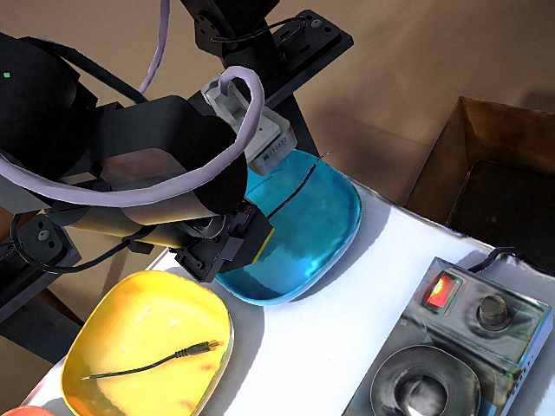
Could you estimate how far the barrel plug cable near (198, 348) is from the camera in millimeters? Use a full sentence.
The barrel plug cable near (198, 348) is at a depth of 523 mm.
Guess how far pixel (162, 312) is from the lens. Give it in millimeters. Use a full sentence.
Relative to the camera, pixel (162, 312) sits at a depth of 566 mm.
More than 190 mm between the camera and pixel (183, 207)?
Yes
Which one is more distant from the lens: pixel (90, 135) or pixel (260, 270)? Tell me briefly.
For pixel (90, 135) versus pixel (260, 270), the deeper object is pixel (260, 270).
Depth of pixel (26, 206) from the viewer in millimeters? Tell me briefly.
Measured from the camera, pixel (26, 206) is 351 mm away.
Estimate the true distance between pixel (260, 270) and the barrel plug cable near (198, 348). Give it in millimeters. Use a full sentence.
In the real scene, pixel (260, 270) and the barrel plug cable near (198, 348) are separated by 88 mm, point to point.
